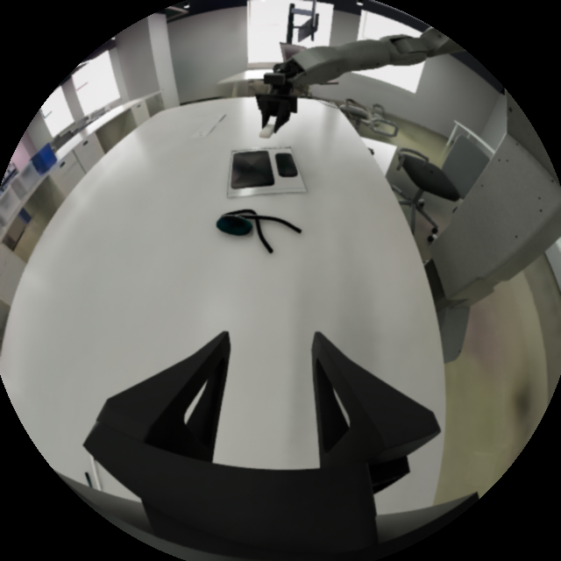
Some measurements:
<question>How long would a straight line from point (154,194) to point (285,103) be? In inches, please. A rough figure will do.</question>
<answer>15 inches</answer>
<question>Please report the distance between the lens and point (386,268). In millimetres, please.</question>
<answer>324 millimetres</answer>
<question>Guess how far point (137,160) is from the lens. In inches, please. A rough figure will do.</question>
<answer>20 inches</answer>
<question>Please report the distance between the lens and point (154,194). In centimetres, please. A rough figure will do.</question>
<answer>41 centimetres</answer>
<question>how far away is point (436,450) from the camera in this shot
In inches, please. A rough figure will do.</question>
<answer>7 inches</answer>
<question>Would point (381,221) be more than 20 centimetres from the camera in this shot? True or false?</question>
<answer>true</answer>
